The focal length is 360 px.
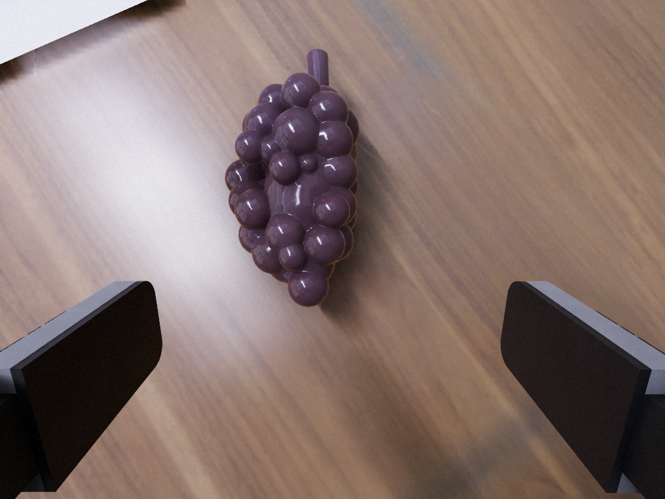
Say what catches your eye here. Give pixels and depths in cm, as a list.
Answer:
- dark purple grapes (305, 218): 17.7 cm

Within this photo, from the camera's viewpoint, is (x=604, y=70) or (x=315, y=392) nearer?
(x=315, y=392)

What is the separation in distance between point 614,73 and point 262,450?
330 millimetres

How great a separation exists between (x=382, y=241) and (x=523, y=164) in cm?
10.5

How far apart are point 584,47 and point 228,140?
0.812 feet

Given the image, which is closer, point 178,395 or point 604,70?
point 178,395

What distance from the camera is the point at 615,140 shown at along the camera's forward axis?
0.234 meters

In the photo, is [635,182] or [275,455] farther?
[635,182]

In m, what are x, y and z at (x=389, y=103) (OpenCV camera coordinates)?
(0.038, -0.096, 0.236)

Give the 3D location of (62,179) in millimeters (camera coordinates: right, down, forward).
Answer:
(-171, -45, 227)

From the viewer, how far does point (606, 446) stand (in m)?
0.055

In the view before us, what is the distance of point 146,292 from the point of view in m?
0.083

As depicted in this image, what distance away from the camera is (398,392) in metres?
0.212

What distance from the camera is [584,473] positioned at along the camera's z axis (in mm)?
207

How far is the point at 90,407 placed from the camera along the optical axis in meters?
0.063

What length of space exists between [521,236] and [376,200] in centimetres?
9.4

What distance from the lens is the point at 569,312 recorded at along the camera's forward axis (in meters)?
0.066

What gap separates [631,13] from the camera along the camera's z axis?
0.246m
